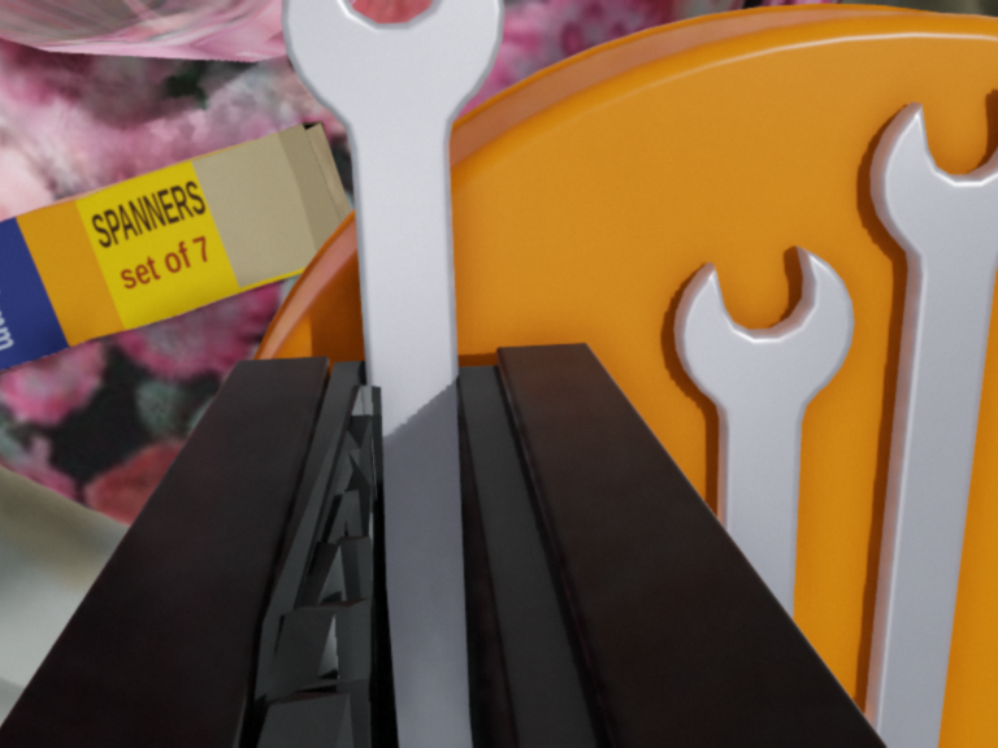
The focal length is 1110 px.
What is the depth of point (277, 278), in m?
0.290
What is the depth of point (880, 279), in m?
0.084
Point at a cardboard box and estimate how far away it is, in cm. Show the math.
Position in the image: (21, 291)
Endpoints: (114, 183), (158, 320)
Apparent span = sqrt((158 - 114)^2 + (320 - 183)^2) = 144 px
Real span ≈ 3.7 cm
Depth = focal length * real span / apparent span = 1110 * 3.7 / 144 = 28.5 cm
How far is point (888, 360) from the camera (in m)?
0.085
